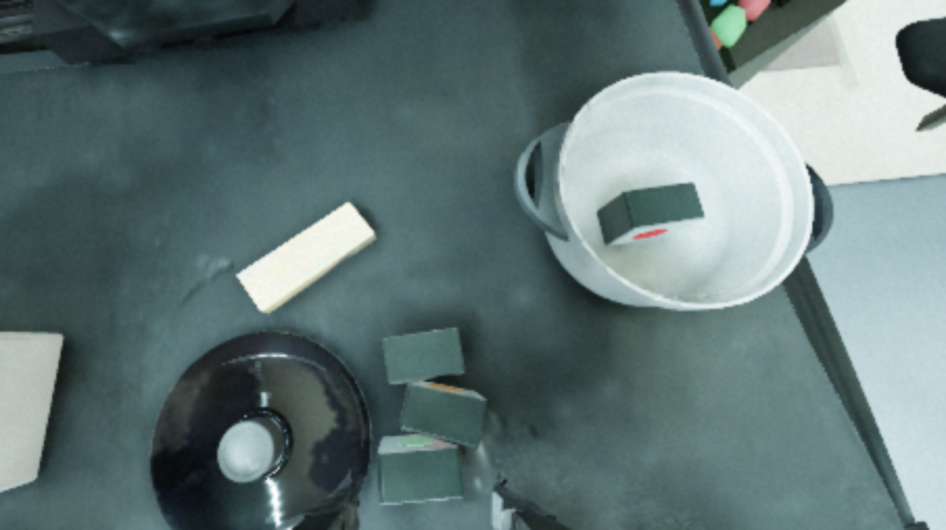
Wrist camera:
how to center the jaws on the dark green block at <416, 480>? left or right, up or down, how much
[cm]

0.4 centimeters to the left, 0.4 centimeters up

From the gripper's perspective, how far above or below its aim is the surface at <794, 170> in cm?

14.4 centimeters up

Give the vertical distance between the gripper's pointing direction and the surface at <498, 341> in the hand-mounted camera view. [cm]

5.8 centimeters up

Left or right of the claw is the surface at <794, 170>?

right

